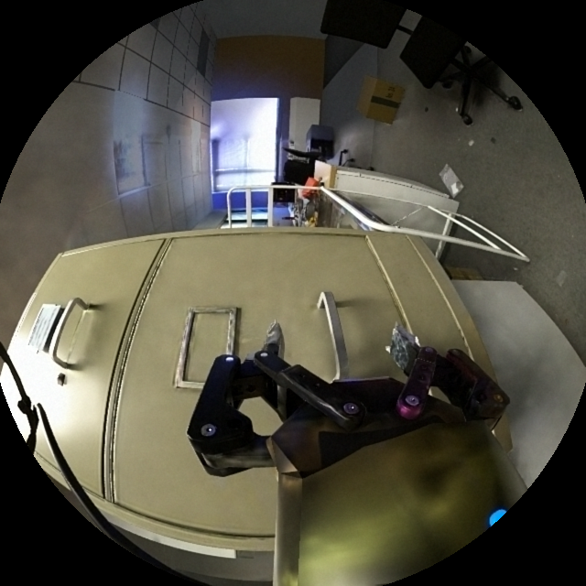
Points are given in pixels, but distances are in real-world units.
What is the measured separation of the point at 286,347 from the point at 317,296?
0.071 metres

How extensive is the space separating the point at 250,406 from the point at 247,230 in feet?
0.781

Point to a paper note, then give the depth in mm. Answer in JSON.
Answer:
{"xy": [54, 311], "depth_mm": 167}

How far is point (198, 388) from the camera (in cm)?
15.7

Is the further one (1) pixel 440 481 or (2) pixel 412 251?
(2) pixel 412 251

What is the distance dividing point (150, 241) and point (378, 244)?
14.18 inches

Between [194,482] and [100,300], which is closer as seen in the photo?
[194,482]

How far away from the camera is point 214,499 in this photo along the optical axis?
0.325ft

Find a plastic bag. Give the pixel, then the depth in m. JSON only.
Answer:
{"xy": [450, 181], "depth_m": 1.004}

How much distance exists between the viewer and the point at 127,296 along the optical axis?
20.9 centimetres

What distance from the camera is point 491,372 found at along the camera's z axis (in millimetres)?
169

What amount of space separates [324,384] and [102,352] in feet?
0.785

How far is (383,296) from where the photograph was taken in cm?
24.1

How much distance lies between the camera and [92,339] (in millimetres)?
165

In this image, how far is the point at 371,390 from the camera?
0.083 meters

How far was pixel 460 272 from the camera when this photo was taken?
87.4 cm

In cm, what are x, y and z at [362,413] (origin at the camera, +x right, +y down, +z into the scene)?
(2.4, 4.2, 6.2)

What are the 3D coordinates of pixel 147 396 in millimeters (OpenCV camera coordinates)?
(-133, 94, 145)

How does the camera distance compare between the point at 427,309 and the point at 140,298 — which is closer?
the point at 140,298
